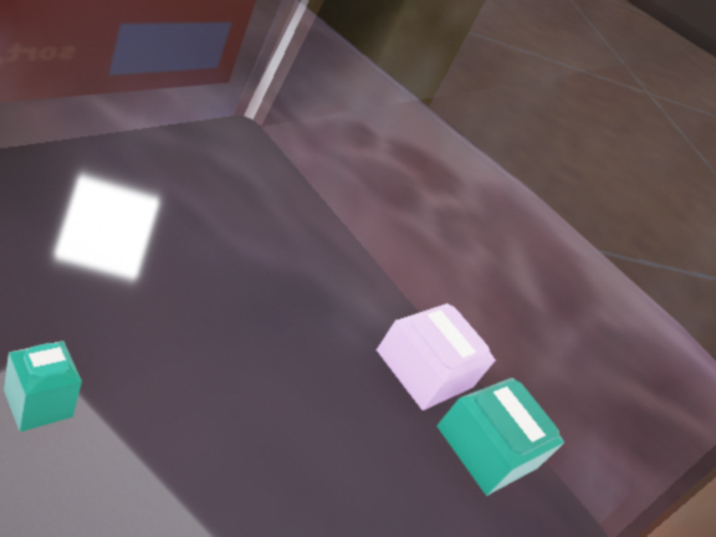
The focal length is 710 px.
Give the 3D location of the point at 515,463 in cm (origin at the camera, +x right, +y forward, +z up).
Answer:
(2.8, 12.6, -3.5)

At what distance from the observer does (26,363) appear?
0.101 metres

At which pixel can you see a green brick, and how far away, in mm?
[49,389], 101 mm

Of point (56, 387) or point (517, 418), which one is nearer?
point (56, 387)

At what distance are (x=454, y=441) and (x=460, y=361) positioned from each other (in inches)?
0.61

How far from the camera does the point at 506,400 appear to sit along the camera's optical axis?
134 millimetres

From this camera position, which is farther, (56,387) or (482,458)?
(482,458)

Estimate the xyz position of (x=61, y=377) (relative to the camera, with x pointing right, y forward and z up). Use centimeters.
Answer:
(-4.3, 10.2, -1.6)

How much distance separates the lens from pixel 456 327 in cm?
14.4

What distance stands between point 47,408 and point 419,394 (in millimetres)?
68

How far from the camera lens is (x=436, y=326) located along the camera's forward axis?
141 millimetres

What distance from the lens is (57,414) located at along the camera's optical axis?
4.21 inches

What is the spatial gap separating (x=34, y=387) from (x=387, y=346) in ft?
0.224

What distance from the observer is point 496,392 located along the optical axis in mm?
134

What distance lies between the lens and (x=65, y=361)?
4.05 inches

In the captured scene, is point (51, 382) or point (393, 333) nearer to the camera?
point (51, 382)

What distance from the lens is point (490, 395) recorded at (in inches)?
5.25
